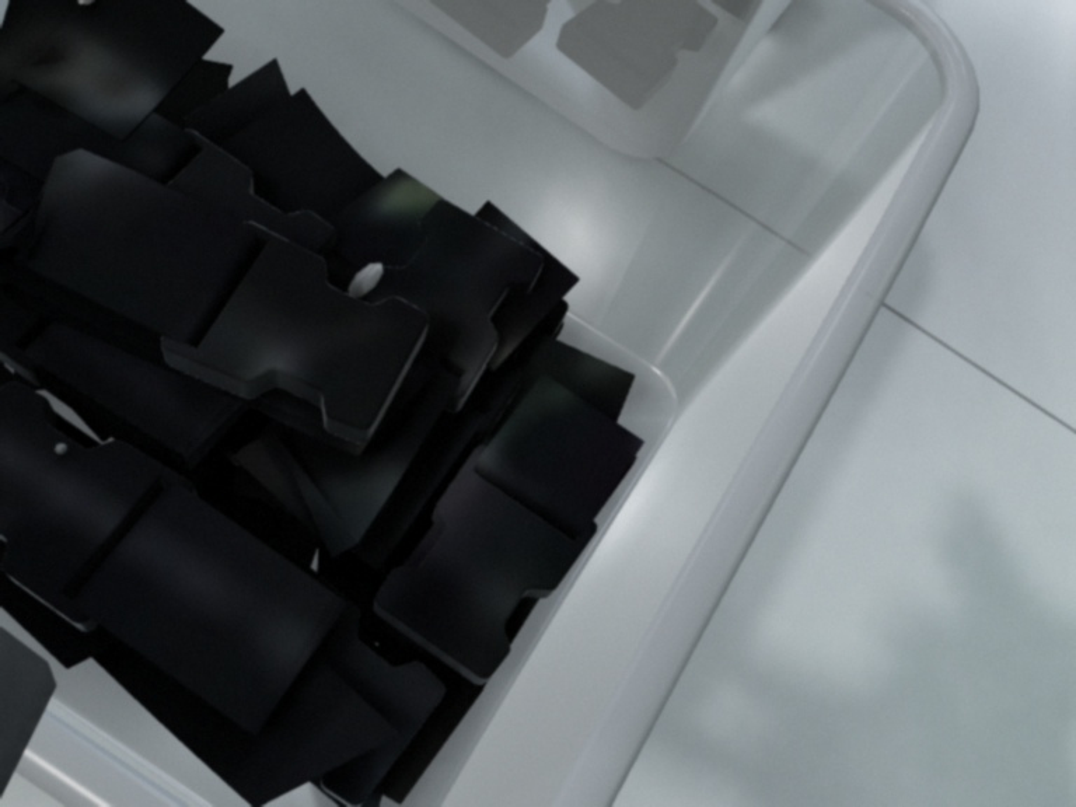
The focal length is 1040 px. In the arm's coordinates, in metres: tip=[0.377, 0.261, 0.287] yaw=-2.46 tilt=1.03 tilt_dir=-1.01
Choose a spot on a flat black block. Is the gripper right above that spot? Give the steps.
Flat black block: at (181, 624)
Where the gripper would land: (388, 749)
Error right in the image ≈ -0.055 m
Error up in the image ≈ 0.027 m
Image right, in the arm's axes = (cos(yaw), sin(yaw)) = (cos(-2.46), sin(-2.46)) = (-0.777, -0.630)
Image up, in the arm's axes = (-sin(yaw), cos(yaw)) = (0.630, -0.777)
Move = error right × image right + error up × image up = -0.055 × (-0.777, -0.630) + 0.027 × (0.630, -0.777) = (0.060, 0.014) m
Goal = tip + move = (0.377, 0.261) + (0.060, 0.014) = (0.437, 0.275) m
Length of the move = √(0.060² + 0.014²) = 0.062 m
Lined up (within 0.02 m)? 0.062 ≥ 0.02, so no
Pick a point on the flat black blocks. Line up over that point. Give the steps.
Flat black blocks: at (58, 262)
Where the gripper would land: (388, 749)
Error right in the image ≈ -0.097 m
Error up in the image ≈ 0.117 m
Image right, in the arm's axes = (cos(yaw), sin(yaw)) = (cos(-2.46), sin(-2.46)) = (-0.777, -0.630)
Image up, in the arm's axes = (-sin(yaw), cos(yaw)) = (0.630, -0.777)
Move = error right × image right + error up × image up = -0.097 × (-0.777, -0.630) + 0.117 × (0.630, -0.777) = (0.149, -0.030) m
Goal = tip + move = (0.377, 0.261) + (0.149, -0.030) = (0.526, 0.231) m
Length of the move = √(0.149² + (-0.030)²) = 0.152 m
Lined up already (within 0.02 m)? 0.152 ≥ 0.02, so no
